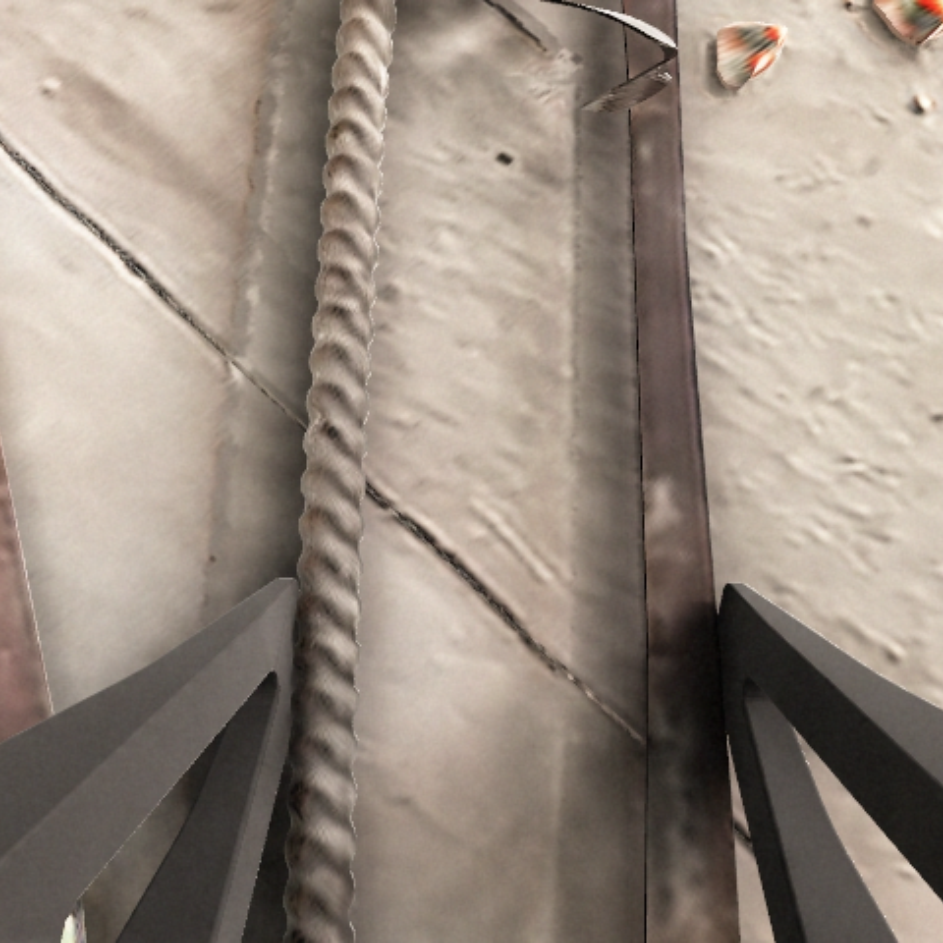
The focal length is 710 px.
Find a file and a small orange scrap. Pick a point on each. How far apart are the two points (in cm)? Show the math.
File: pixel (10, 688), depth ≈ 11.0 cm
Small orange scrap: pixel (737, 48), depth ≈ 13.5 cm
Offset across the image ≈ 16.8 cm
Depth offset = 13.5 - 11.0 = 2.5 cm
Straight-line distance = √(offset across the image² + depth offset²) = √(16.8² + 2.5²) = 17.0 cm
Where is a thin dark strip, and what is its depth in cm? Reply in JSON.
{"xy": [637, 89], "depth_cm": 12.3}
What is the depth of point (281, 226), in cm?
13.5
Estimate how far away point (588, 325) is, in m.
0.130
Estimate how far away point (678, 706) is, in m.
0.111
